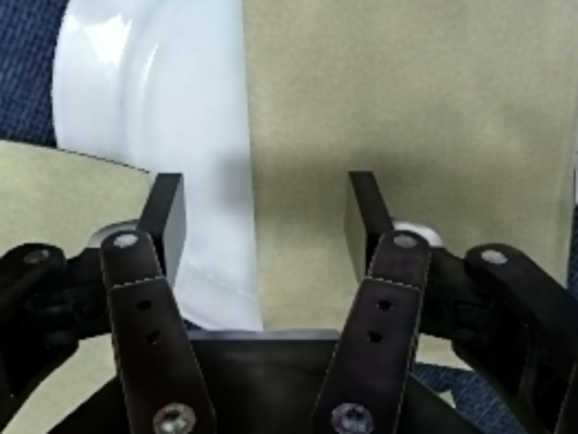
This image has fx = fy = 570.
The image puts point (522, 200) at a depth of 188 mm.
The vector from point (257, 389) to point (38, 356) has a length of 62 mm.
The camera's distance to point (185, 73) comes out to 176 mm.
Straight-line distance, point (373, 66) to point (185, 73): 59 mm.
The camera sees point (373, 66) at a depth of 170 mm.
